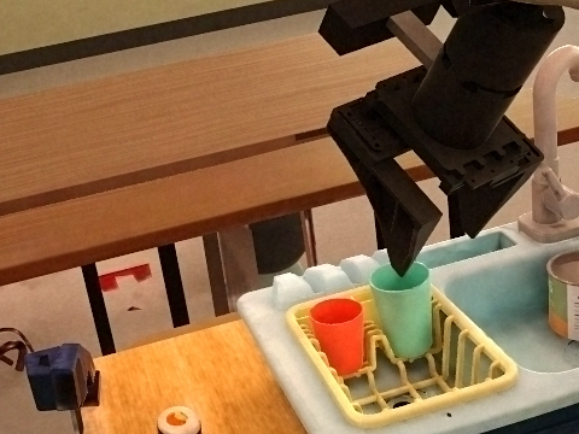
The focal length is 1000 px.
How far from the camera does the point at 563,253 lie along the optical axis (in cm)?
88.2

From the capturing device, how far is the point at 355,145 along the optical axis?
2.180 ft

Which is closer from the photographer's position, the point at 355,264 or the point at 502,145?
the point at 502,145

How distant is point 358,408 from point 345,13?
0.28 metres

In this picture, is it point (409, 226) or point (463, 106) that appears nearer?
point (463, 106)

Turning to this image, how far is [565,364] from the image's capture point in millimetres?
826

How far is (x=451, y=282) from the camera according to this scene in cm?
87.4

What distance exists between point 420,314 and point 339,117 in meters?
0.21

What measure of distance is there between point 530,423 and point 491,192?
0.17 m

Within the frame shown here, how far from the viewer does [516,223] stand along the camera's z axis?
953mm

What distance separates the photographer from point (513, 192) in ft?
2.37

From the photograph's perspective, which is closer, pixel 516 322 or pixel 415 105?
pixel 415 105

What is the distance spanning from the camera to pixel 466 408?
2.287 feet

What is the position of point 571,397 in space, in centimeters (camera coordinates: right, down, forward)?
(19.6, 12.6, 69.7)

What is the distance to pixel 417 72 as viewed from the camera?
70.4 centimetres

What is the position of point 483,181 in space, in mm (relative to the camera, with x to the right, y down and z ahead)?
(127, -23, 656)

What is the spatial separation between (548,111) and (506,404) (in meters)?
0.30

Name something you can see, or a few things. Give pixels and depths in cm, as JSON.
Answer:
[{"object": "red cup", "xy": [343, 334], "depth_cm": 79.0}, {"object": "blue clamp", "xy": [69, 375], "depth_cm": 83.0}, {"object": "green cup", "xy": [409, 317], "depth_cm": 80.1}, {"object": "sushi roll", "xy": [180, 421], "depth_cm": 81.2}, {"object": "yellow dish rack", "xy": [294, 323], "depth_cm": 81.9}]
